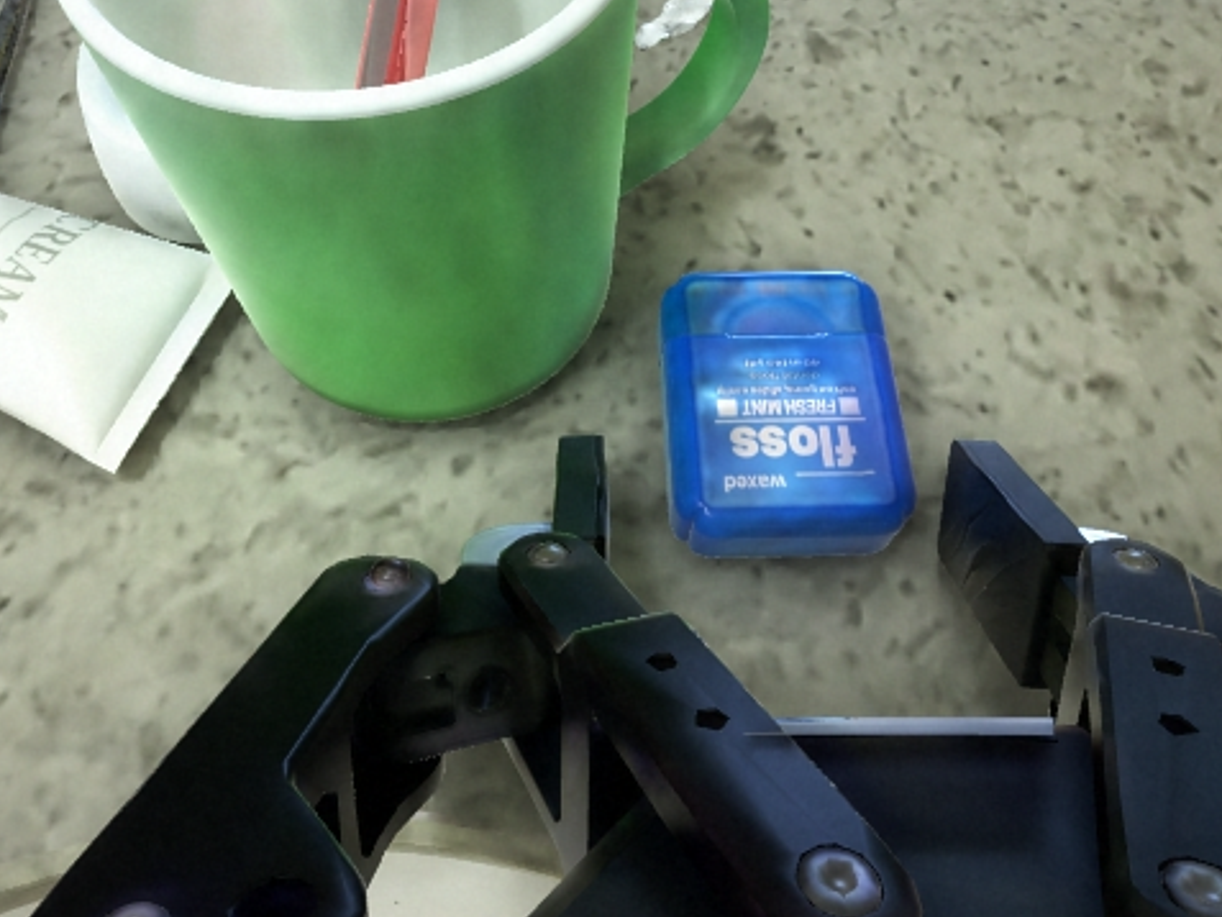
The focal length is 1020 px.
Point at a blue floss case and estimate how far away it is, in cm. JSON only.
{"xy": [762, 480], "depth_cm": 16.6}
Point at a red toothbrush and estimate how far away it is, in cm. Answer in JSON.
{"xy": [398, 19], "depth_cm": 15.5}
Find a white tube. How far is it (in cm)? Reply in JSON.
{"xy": [134, 321], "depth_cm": 18.5}
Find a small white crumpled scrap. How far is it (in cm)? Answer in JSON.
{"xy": [692, 11], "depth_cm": 24.2}
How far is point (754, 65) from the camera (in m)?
0.178
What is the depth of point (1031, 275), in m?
0.208
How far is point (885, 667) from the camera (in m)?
0.168
